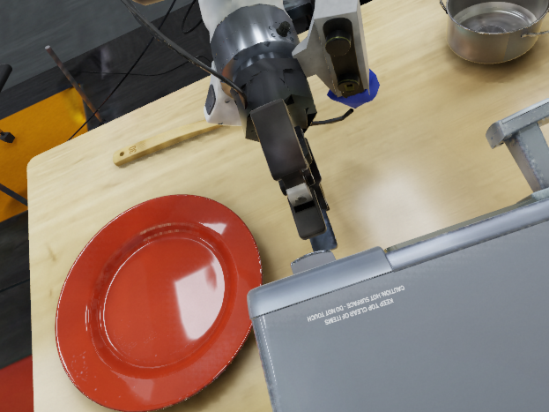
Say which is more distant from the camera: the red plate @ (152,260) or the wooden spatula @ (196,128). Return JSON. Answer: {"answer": "wooden spatula"}
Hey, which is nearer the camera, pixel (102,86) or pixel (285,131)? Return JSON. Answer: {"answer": "pixel (285,131)"}
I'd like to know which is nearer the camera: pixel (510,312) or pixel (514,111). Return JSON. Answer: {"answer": "pixel (510,312)"}
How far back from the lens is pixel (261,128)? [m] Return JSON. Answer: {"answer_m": 0.337}
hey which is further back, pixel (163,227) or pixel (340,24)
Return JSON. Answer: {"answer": "pixel (163,227)"}
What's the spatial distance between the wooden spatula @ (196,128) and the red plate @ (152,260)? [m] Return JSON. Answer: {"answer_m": 0.204}
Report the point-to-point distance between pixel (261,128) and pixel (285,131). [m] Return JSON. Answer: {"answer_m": 0.019}
